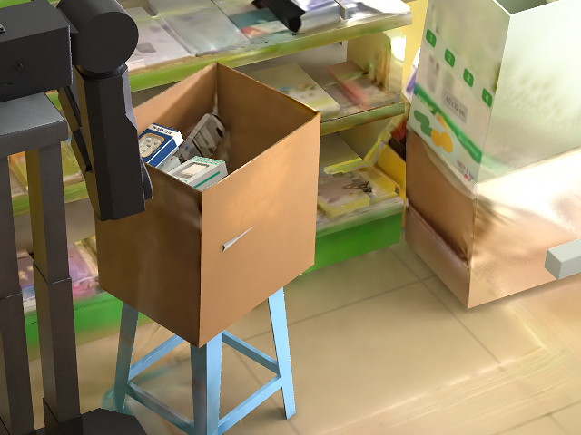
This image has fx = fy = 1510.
depth reading for the surface at [217, 413] - 354 centimetres
distance camera to the light blue stool at [209, 408] - 350 centimetres
the surface at [275, 158] observed depth - 323 centimetres
closest between the surface at [203, 60] and the surface at [186, 211] - The surface at [186, 211]
